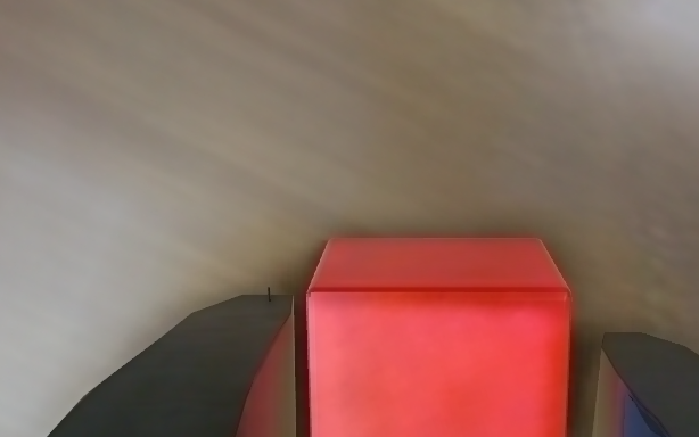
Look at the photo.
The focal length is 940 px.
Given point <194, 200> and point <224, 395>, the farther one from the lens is point <194, 200>.
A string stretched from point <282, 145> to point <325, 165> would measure 6mm.
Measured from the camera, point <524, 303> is 102mm away.
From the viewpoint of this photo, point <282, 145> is 128mm away.
